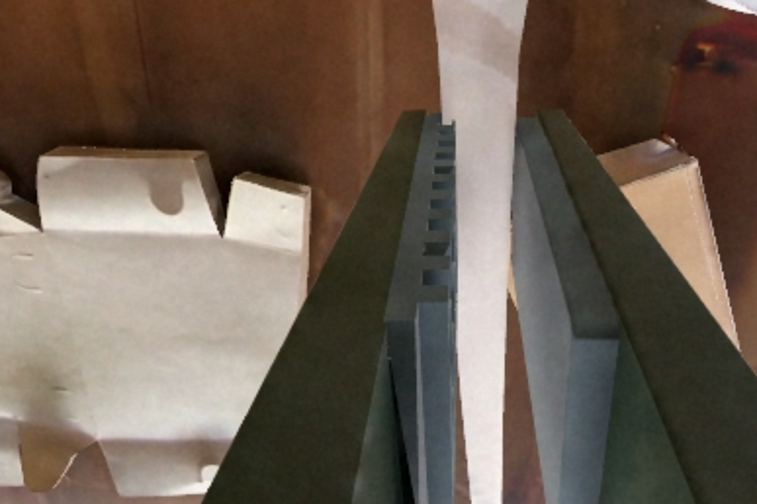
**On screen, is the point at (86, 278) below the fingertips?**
yes

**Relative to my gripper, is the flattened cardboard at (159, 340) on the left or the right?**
left

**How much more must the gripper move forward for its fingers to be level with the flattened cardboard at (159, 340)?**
about 19.4 cm

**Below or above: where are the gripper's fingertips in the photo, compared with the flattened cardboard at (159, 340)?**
above

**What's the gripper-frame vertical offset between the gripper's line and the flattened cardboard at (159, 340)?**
down: 18.4 cm

